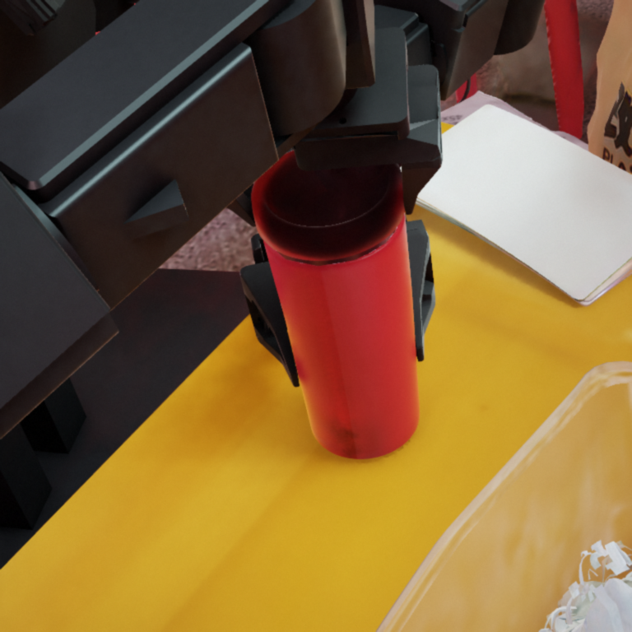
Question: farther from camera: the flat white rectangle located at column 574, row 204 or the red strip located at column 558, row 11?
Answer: The red strip

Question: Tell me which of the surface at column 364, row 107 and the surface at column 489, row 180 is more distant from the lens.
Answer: The surface at column 489, row 180

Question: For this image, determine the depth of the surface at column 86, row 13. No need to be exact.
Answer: 95 centimetres

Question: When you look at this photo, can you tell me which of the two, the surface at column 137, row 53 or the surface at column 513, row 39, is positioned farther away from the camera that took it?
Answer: The surface at column 513, row 39

